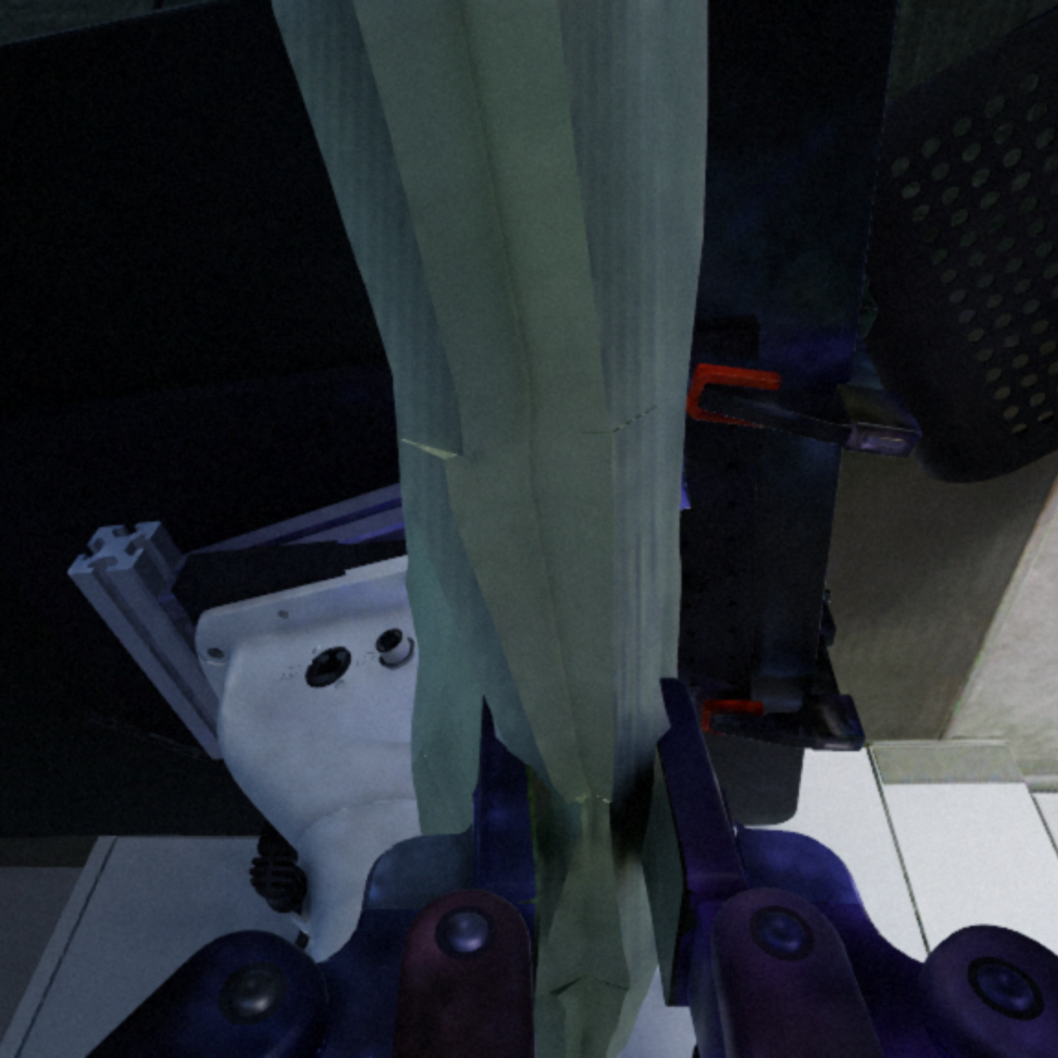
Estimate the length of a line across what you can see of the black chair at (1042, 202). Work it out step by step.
Actual size ≈ 37.0 cm
Opposite edges: (1042, 13), (1042, 457)
Size in pixels = 457 - 13 = 444 px
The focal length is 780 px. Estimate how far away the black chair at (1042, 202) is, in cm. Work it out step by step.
Depth = focal length * actual size / size in pixels = 780 * 37.0 / 444 = 65.0 cm
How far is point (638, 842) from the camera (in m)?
0.108
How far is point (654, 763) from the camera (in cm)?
10.2
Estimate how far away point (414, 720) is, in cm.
17.8
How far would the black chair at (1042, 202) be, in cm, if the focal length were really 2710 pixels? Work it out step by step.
Depth = focal length * actual size / size in pixels = 2710 * 37.0 / 444 = 225.8 cm
